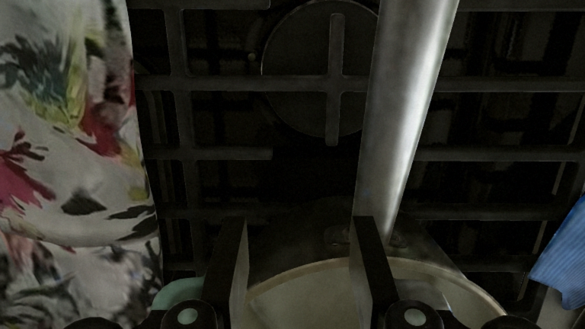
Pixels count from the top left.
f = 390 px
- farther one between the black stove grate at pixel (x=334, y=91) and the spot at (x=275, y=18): The spot at (x=275, y=18).
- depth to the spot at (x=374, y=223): 12.1 cm.
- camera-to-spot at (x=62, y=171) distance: 26.3 cm.
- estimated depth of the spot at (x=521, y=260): 32.6 cm.
